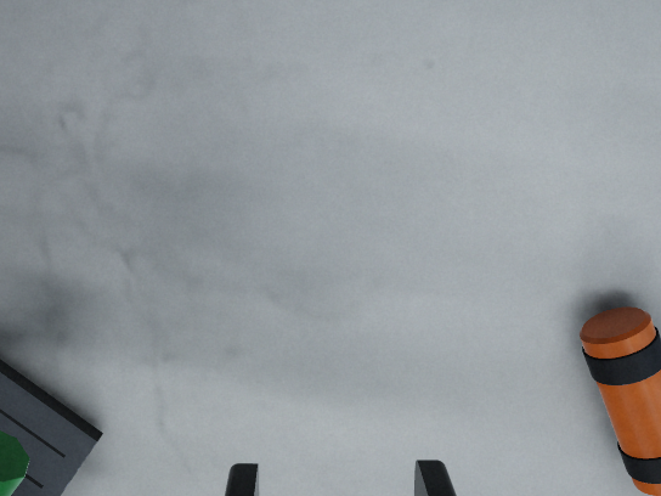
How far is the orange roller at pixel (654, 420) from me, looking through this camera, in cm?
24 centimetres
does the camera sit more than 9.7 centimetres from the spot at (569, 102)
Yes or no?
yes
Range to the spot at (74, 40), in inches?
9 inches
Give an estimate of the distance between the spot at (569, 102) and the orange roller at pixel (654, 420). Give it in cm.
10 centimetres
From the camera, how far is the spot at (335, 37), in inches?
9 inches
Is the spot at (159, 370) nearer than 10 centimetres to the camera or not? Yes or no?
no
